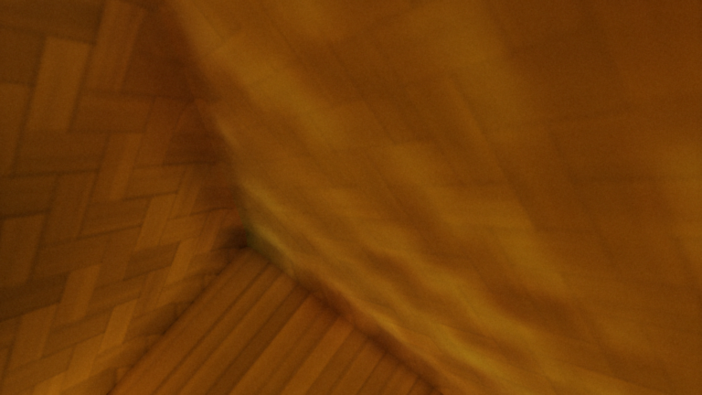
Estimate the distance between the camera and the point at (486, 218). About 14.0 cm from the camera.
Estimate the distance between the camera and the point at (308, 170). About 19.6 cm from the camera.
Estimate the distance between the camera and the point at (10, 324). About 19.8 cm from the camera.
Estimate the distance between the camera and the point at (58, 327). About 22.3 cm from the camera.
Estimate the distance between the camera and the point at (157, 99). About 20.0 cm from the camera.
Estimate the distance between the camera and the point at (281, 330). About 29.8 cm from the camera.
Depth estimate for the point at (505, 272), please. It's roughly 15.4 cm from the lens.
